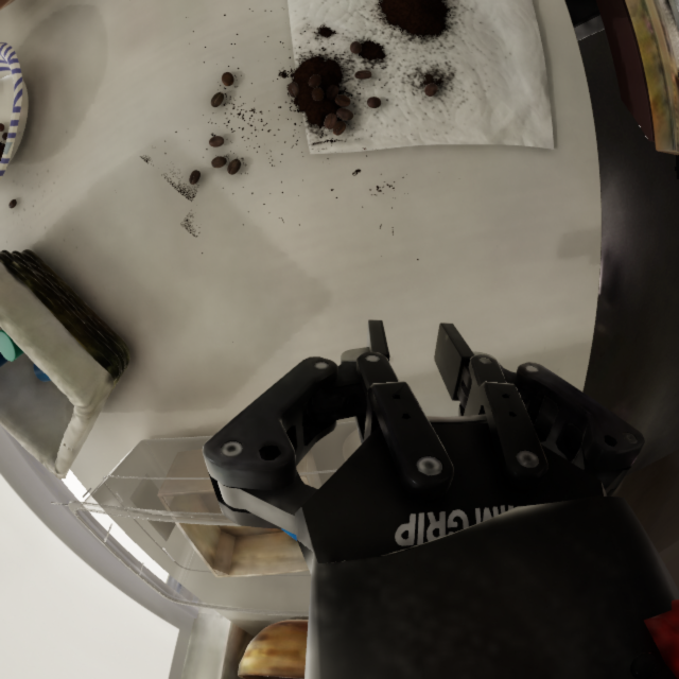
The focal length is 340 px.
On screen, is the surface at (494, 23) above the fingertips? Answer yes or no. Yes.
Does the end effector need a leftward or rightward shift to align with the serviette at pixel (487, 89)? Right, that's it.
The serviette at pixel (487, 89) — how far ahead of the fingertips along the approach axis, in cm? About 7.8 cm along the axis.
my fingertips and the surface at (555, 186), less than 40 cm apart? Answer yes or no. yes
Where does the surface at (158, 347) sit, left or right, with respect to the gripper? Left, as far as I can tell.
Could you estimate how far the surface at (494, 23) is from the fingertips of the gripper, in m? Something like 0.232 m.
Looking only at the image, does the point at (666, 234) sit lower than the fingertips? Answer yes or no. No.
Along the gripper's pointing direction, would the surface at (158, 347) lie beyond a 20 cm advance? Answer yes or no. no
